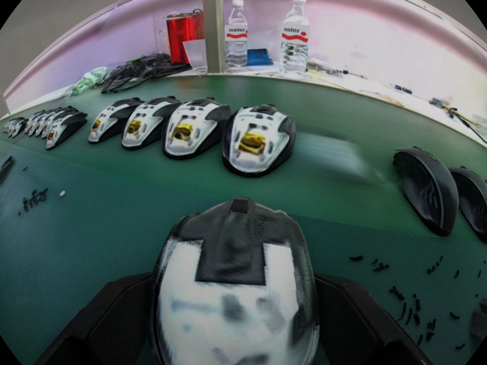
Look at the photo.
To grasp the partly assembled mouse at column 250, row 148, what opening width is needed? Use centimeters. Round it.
My estimate is 7 cm.
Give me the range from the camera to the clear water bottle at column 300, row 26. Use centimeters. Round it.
About 34 cm from the camera.
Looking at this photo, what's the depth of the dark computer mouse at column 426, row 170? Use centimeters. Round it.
Around 13 cm.
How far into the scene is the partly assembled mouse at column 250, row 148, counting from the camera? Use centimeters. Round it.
Around 17 cm.
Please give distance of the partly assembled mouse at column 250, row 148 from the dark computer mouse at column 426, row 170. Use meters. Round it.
They're about 0.17 m apart.
